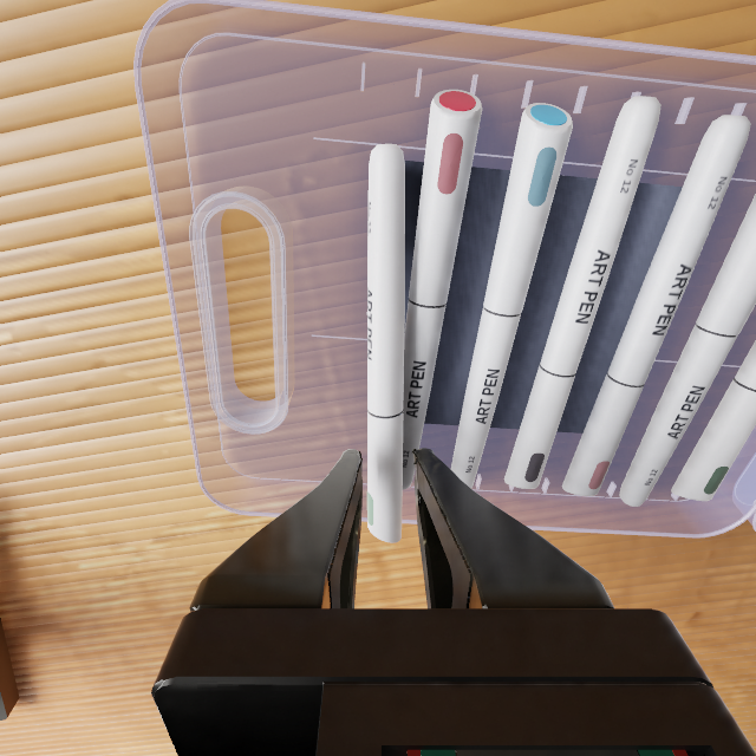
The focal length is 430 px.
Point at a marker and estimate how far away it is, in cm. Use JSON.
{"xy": [390, 183], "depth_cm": 11.2}
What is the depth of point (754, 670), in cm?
26.2
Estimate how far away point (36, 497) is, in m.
0.185
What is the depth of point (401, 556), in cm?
20.6
